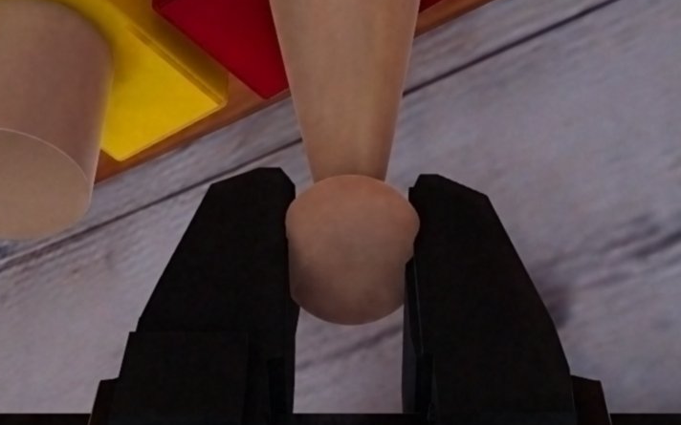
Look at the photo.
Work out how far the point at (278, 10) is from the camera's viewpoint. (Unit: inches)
6.9 inches.
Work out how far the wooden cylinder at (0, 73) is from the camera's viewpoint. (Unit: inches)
7.0 inches.
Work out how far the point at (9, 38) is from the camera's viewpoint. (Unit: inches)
7.2 inches.
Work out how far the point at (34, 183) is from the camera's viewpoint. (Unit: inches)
7.2 inches.
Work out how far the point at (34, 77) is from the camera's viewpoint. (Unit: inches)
7.1 inches.
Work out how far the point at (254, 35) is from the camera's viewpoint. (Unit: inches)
7.8 inches.
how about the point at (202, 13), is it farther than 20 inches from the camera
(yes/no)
No.
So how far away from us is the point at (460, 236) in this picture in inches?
5.8 inches.
